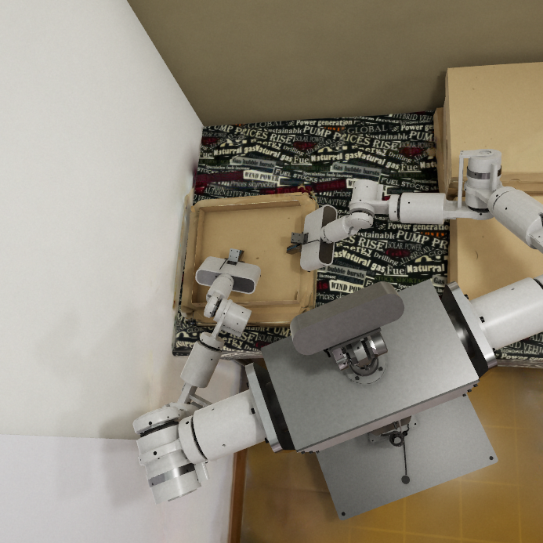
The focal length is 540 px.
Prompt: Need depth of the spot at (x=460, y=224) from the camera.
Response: From the viewpoint of this photo, the spot at (x=460, y=224) is 1.38 meters away.

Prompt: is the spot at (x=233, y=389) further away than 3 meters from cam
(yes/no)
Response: No

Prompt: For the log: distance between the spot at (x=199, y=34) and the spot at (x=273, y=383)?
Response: The spot at (x=199, y=34) and the spot at (x=273, y=383) sit about 1.03 meters from each other.

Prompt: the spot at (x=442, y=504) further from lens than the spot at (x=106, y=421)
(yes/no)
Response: Yes

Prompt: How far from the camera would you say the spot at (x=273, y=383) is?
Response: The distance from the camera to the spot at (x=273, y=383) is 0.88 meters.

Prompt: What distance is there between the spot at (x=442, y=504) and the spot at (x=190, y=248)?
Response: From the spot at (x=442, y=504) to the spot at (x=190, y=248) it is 1.35 meters.

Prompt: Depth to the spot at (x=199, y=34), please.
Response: Measured from the camera, the spot at (x=199, y=34) is 1.46 meters away.

